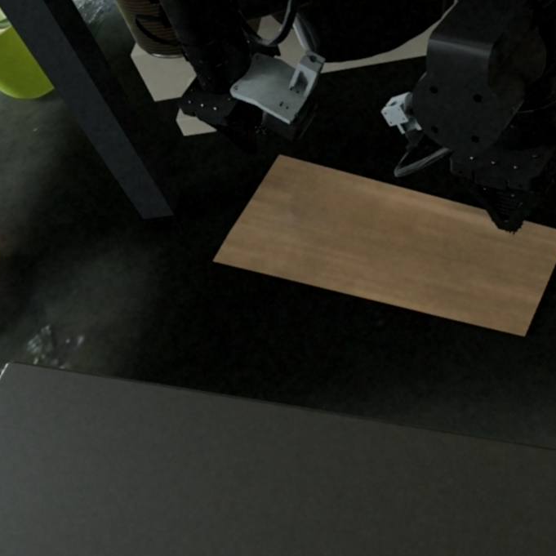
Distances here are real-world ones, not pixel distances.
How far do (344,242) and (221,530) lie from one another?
383 millimetres

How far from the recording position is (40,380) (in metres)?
0.370

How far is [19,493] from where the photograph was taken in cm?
32.4

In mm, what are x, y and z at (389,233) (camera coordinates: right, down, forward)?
(116, -45, 602)

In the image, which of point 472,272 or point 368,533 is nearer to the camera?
point 368,533

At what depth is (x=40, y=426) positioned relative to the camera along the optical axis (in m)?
0.348

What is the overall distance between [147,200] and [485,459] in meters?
0.520

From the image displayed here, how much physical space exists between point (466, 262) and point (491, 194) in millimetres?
94

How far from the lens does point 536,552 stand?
23.8cm

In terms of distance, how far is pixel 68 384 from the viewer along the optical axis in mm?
361

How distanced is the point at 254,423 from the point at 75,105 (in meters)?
0.416

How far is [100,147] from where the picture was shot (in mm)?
625

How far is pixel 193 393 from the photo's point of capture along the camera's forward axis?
1.087ft

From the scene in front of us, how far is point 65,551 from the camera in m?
0.295

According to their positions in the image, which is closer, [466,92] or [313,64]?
[466,92]

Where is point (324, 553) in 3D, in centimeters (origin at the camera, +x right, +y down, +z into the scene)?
(2.2, 12.8, 26.0)

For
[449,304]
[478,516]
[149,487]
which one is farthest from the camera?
[449,304]

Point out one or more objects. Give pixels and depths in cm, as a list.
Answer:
- brown board (350,213): 63.4 cm
